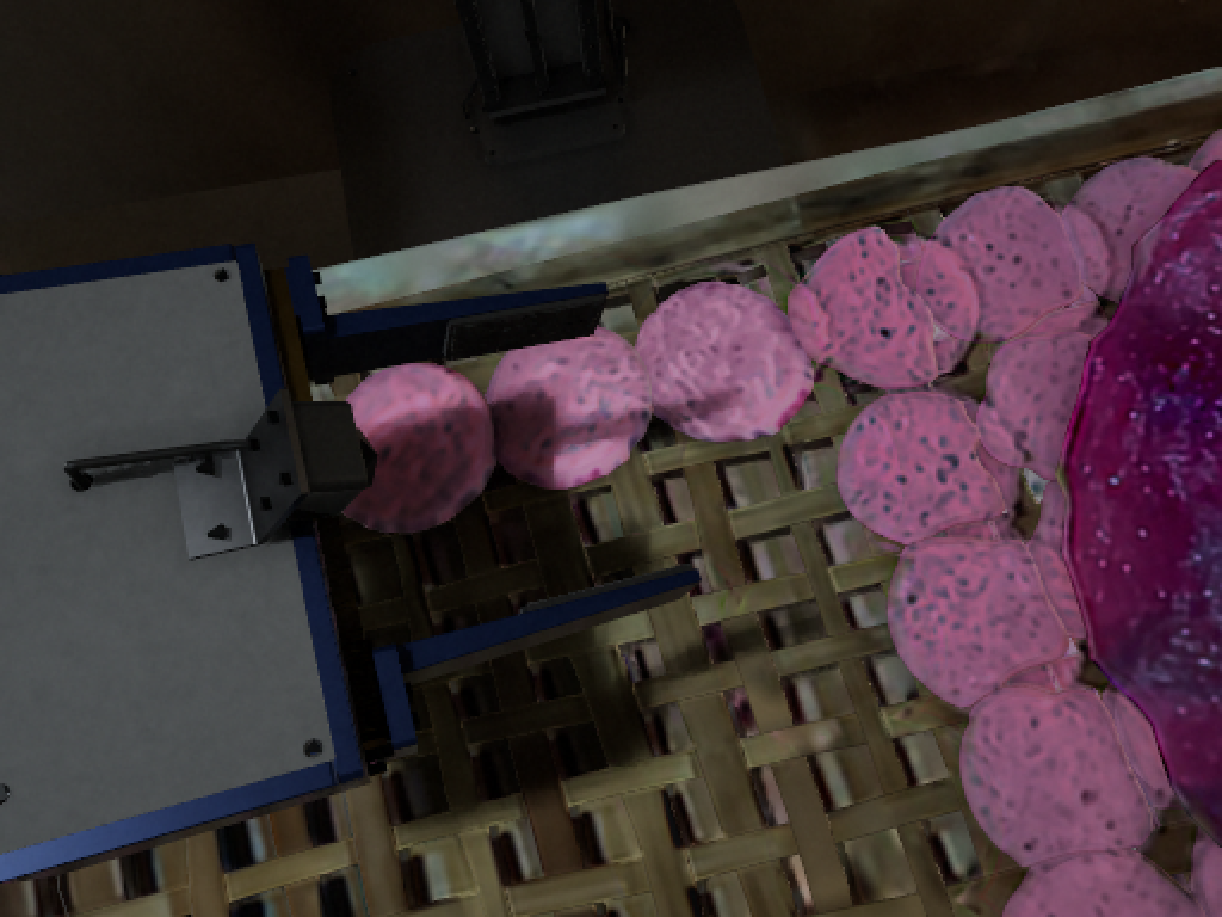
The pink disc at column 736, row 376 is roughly 72 millimetres across.
